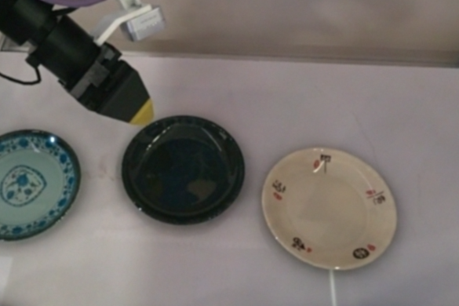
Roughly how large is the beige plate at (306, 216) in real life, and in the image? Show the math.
Real size ≈ 15.2 cm
Edges: (266, 177), (391, 239)
Size in the image = √((391 − 266)² + (239 − 177)²) = 140 px
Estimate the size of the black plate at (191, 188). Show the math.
Real size ≈ 15.2 cm
Edges: (120, 170), (245, 170)
Size in the image = 245 − 120 = 125 px
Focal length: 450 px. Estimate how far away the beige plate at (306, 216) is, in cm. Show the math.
Depth = focal length × real size ÷ size in the image = 450 × 15.2 ÷ 140 = 48.9 cm
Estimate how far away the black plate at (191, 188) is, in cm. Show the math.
Depth = focal length × real size ÷ size in the image = 450 × 15.2 ÷ 125 = 54.7 cm
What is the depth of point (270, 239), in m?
0.531
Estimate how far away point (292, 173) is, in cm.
56.3
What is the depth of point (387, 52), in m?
0.698
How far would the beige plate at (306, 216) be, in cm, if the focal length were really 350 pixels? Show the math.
Depth = focal length × real size ÷ size in the image = 350 × 15.2 ÷ 140 = 38.0 cm
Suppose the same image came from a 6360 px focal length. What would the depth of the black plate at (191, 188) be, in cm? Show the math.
Depth = focal length × real size ÷ size in the image = 6360 × 15.2 ÷ 125 = 773.4 cm
